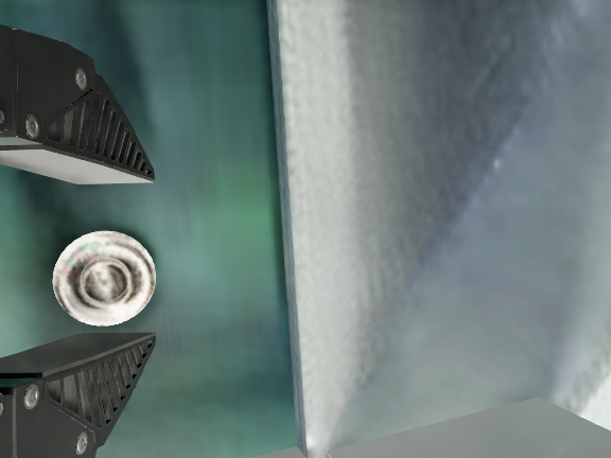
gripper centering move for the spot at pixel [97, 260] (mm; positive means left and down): [12, 1]
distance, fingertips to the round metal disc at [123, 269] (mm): 14
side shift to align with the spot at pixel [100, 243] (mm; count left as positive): 12
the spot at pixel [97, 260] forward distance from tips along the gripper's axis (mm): 8
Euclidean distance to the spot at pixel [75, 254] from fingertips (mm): 20
